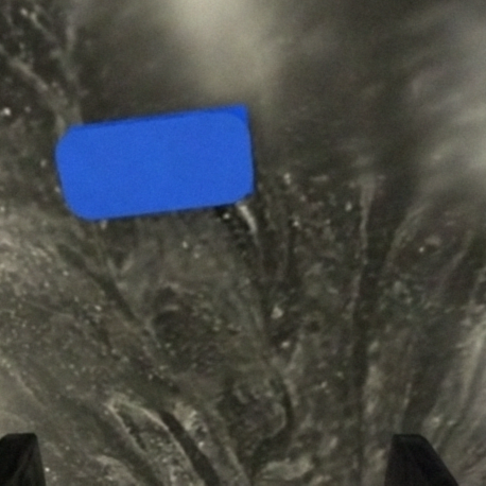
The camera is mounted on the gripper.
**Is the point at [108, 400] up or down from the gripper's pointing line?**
down

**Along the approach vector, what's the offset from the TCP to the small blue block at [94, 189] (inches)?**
around 1 in

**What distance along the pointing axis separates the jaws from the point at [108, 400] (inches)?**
around 3 in

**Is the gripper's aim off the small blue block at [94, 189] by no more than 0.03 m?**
no

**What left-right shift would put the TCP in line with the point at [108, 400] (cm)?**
left: 6 cm

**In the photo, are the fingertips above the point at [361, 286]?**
no

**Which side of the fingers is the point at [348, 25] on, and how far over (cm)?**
right: 6 cm

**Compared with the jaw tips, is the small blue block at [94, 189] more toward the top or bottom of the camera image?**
top

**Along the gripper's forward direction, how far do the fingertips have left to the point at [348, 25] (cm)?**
around 9 cm

